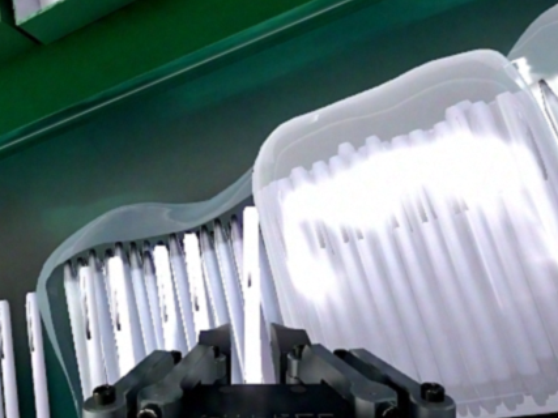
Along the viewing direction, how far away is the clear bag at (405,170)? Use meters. About 0.200 m.
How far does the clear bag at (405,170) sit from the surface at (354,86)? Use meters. About 0.091 m.
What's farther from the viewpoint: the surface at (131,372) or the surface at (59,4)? The surface at (59,4).
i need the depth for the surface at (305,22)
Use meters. About 0.271 m.
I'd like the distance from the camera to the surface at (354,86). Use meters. About 0.273 m.
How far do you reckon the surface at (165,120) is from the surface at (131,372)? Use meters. About 0.203 m.
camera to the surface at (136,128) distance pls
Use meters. About 0.301 m.
